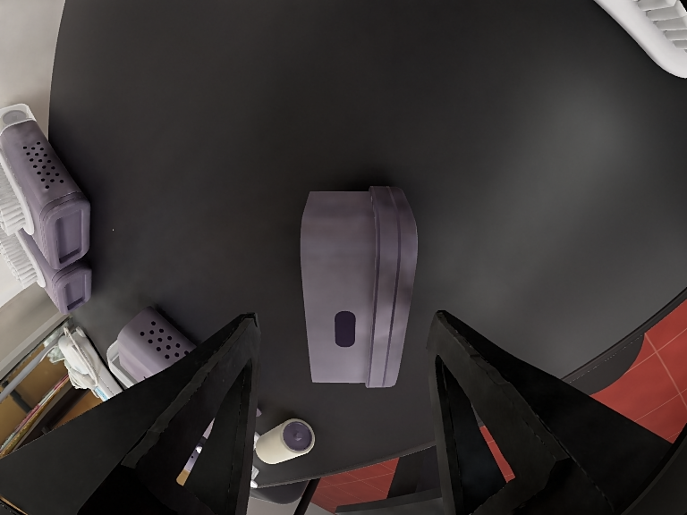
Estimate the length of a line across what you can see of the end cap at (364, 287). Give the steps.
Physical size ≈ 3.2 cm
Edges: (302, 287), (413, 287)
Apparent size = 413 - 302 = 111 px
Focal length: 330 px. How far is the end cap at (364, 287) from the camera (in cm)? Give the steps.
Distance from the camera = focal length · physical size / apparent size = 330 · 3.2 / 111 = 9.5 cm
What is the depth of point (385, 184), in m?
0.121
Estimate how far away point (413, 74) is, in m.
0.097
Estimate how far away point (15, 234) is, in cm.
20.9
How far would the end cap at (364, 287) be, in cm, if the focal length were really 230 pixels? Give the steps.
Distance from the camera = focal length · physical size / apparent size = 230 · 3.2 / 111 = 6.6 cm
